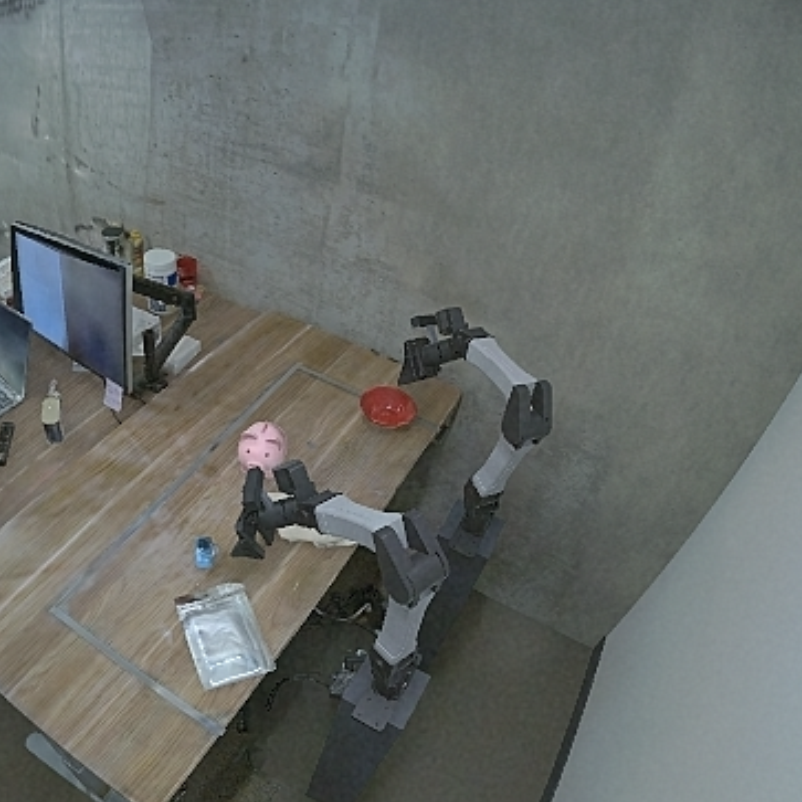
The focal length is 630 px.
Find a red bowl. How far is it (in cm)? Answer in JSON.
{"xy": [392, 414], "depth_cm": 182.1}
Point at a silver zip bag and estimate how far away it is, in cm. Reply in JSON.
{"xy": [239, 644], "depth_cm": 124.9}
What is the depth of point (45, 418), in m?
1.618
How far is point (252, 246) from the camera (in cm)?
205.8
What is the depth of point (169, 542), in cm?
143.3
